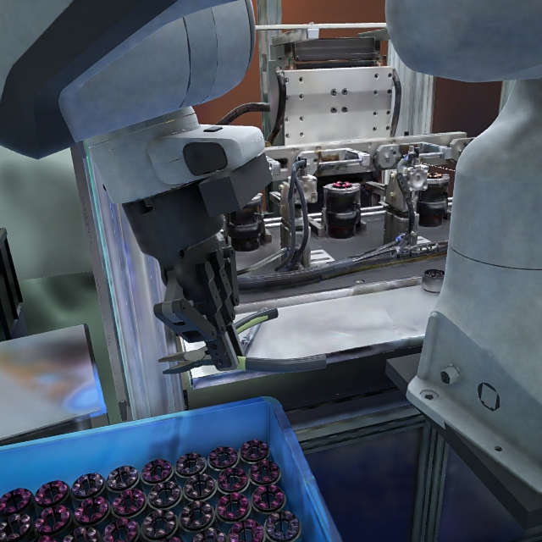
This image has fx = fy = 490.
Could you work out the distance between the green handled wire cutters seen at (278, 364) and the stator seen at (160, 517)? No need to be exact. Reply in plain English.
19 centimetres
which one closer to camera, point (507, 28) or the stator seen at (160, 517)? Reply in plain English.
Point (507, 28) is in front.
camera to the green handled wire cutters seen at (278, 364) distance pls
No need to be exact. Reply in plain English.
45 centimetres.
